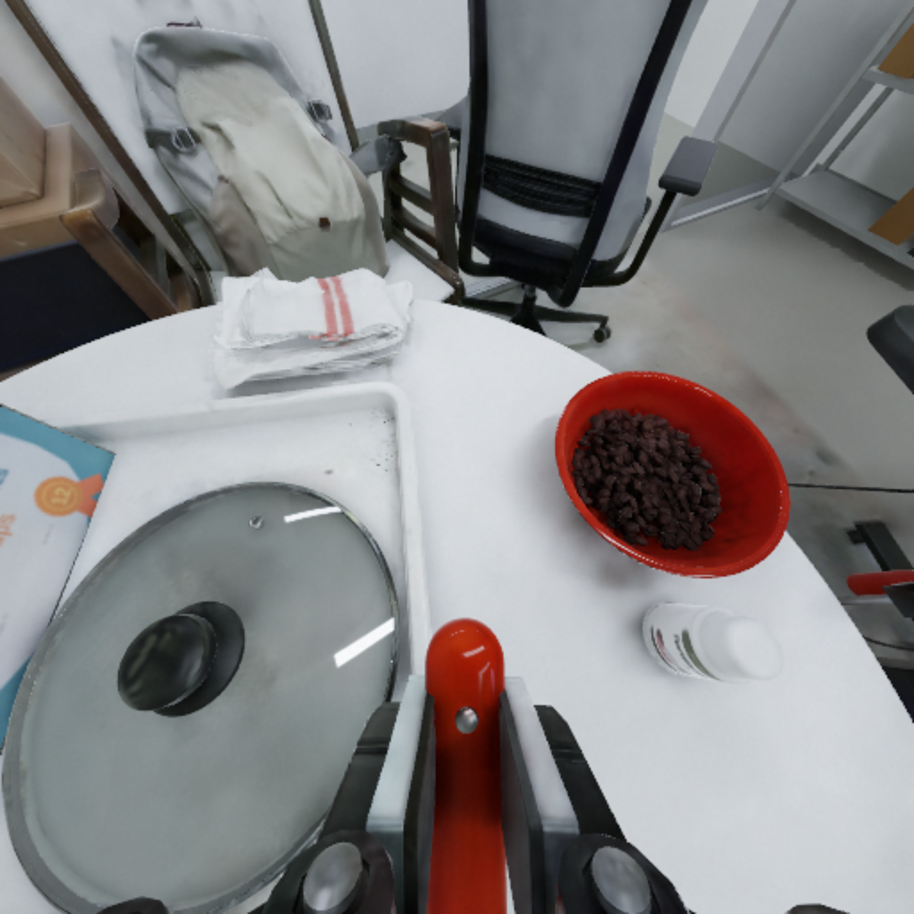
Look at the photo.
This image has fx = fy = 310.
> The white towel at column 370, row 306 is how far from the camera in m?
0.317
> Current distance from fingertips to the red bowl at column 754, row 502 in m?
0.269
> distance from fingertips to the white bottle in m?
0.176
> wrist camera: gripper needs up or down to point at the white towel at column 370, row 306?
up
